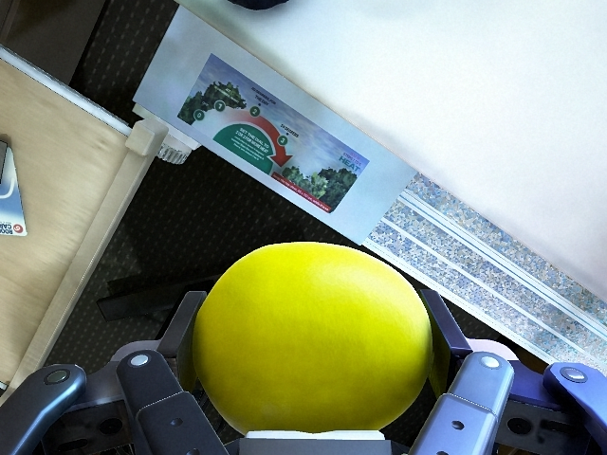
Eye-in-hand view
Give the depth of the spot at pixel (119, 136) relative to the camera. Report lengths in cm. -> 36.5 cm
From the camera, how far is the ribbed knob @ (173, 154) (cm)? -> 47.7 cm
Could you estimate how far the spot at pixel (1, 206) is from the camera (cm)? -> 38.7 cm
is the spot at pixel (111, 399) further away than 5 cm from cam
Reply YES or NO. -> YES
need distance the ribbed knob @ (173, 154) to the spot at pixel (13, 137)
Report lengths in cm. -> 15.4 cm
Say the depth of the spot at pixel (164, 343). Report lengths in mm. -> 118 mm
